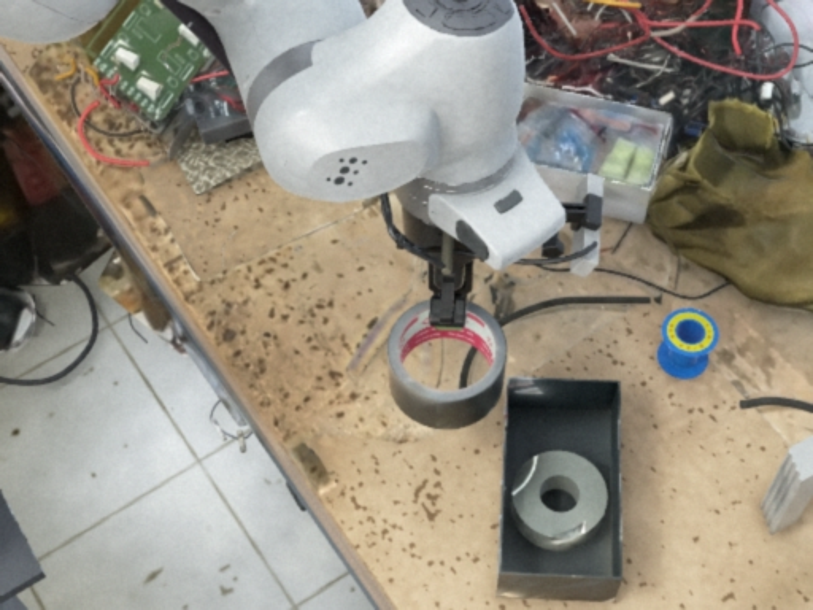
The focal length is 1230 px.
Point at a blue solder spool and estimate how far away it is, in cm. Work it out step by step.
Pixel: (697, 329)
Endpoints: (675, 377), (697, 310)
Size in pixels = sqrt((697 - 675)^2 + (377 - 310)^2) = 71 px
Real size ≈ 6.6 cm
Depth = focal length * real size / size in pixels = 1230 * 6.6 / 71 = 114.3 cm
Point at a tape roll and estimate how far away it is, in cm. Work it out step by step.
Pixel: (480, 321)
Endpoints: (387, 364), (506, 364)
Size in pixels = 506 - 387 = 119 px
Real size ≈ 9.6 cm
Depth = focal length * real size / size in pixels = 1230 * 9.6 / 119 = 99.2 cm
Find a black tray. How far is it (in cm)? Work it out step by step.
Pixel: (553, 401)
Endpoints: (558, 600), (567, 378)
Size in pixels = sqrt((567 - 558)^2 + (600 - 378)^2) = 222 px
Real size ≈ 19.1 cm
Depth = focal length * real size / size in pixels = 1230 * 19.1 / 222 = 105.8 cm
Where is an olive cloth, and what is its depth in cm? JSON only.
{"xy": [737, 224], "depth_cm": 116.8}
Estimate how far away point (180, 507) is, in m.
1.923
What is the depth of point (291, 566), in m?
1.864
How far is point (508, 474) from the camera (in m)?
1.077
